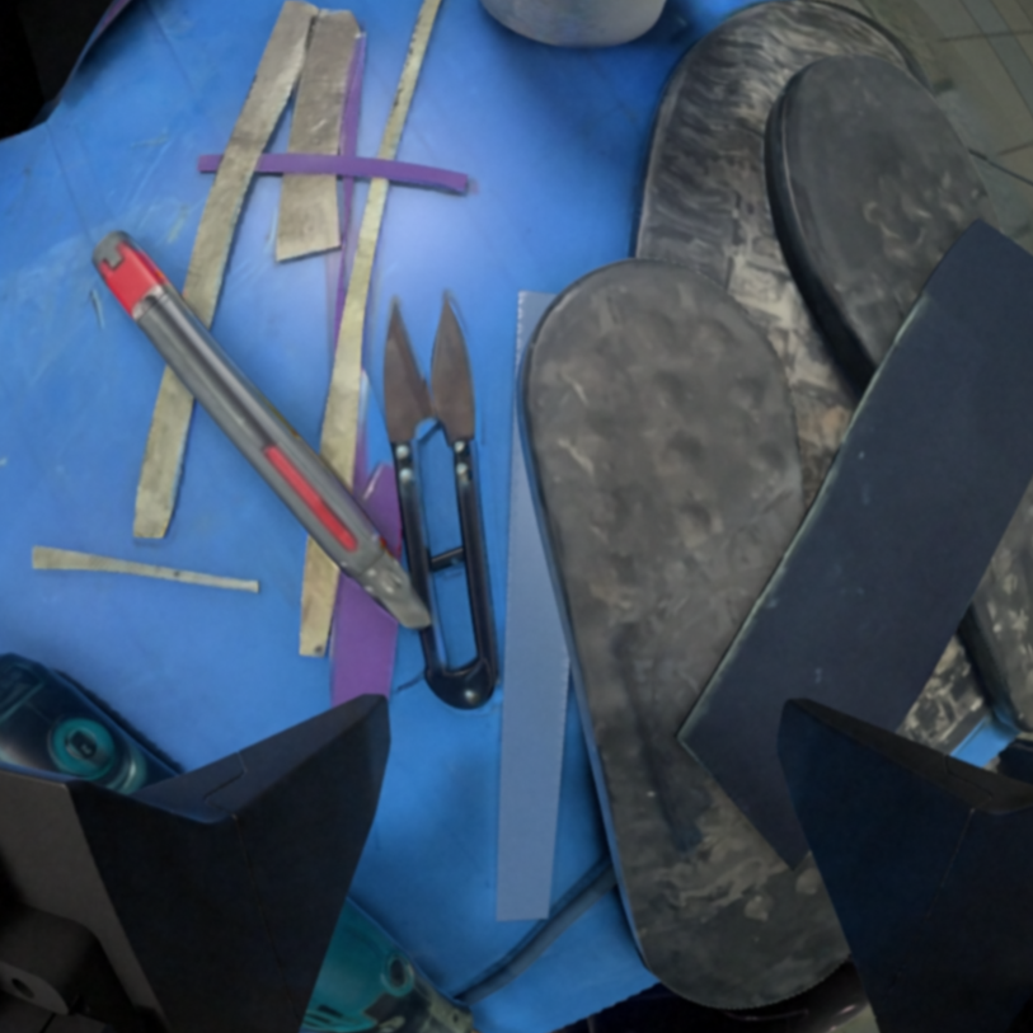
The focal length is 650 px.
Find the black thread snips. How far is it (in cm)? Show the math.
Position in the image: (411, 419)
Endpoints: (433, 348), (450, 706)
Span in pixels = sqrt((450 - 433)^2 + (706 - 348)^2) = 358 px
Real span ≈ 10.3 cm
Depth = focal length * real span / span in pixels = 650 * 10.3 / 358 = 18.7 cm
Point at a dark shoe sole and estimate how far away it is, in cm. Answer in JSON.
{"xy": [641, 554], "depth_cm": 16.4}
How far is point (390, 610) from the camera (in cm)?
17.6
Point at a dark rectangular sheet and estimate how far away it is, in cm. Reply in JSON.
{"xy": [963, 425], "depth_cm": 16.2}
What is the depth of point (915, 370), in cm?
15.7
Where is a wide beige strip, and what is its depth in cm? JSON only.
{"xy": [314, 83], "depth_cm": 14.7}
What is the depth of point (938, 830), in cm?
6.3
